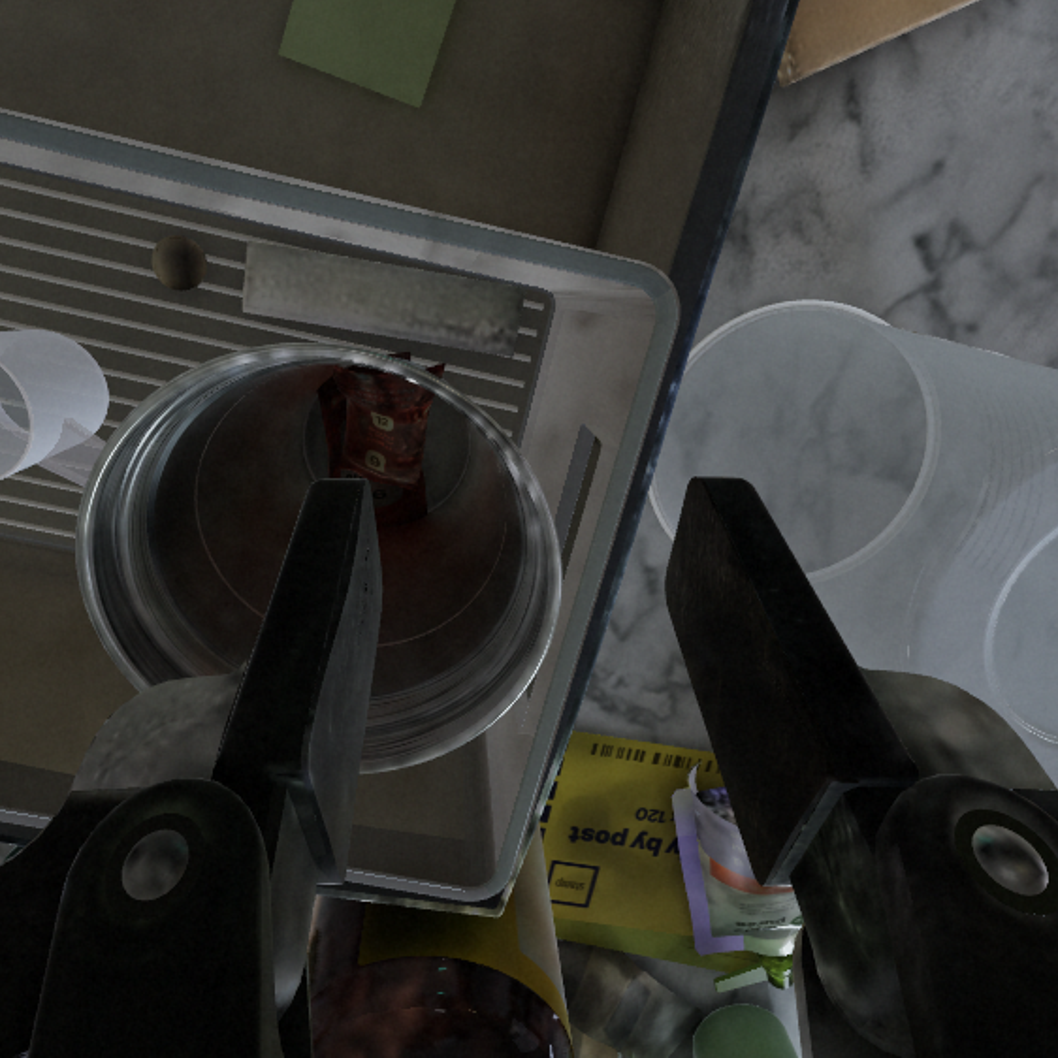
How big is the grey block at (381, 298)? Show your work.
True size ≈ 9.4 cm
Edges: (244, 275), (519, 321)
Size in the image = √((519 − 244)² + (321 − 275)²) = 279 px
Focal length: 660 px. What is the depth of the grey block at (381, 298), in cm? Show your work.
Depth = focal length × true size ÷ size in the image = 660 × 9.4 ÷ 279 = 22.2 cm
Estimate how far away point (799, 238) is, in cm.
24.2
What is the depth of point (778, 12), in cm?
12.4
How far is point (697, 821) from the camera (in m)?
0.288
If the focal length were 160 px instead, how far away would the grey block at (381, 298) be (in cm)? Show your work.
Depth = focal length × true size ÷ size in the image = 160 × 9.4 ÷ 279 = 5.4 cm
